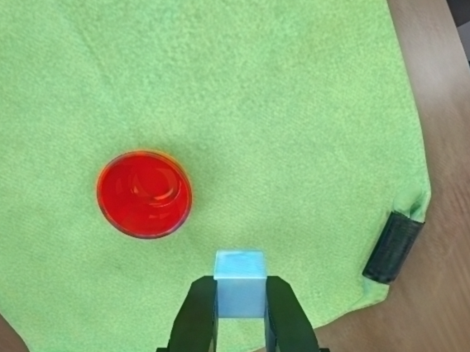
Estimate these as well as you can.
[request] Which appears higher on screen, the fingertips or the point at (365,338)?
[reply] The fingertips
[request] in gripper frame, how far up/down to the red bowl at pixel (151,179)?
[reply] Up 4.2 centimetres
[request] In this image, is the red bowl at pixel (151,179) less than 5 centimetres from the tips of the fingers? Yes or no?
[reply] No
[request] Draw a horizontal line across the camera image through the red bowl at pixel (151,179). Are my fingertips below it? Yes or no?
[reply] Yes
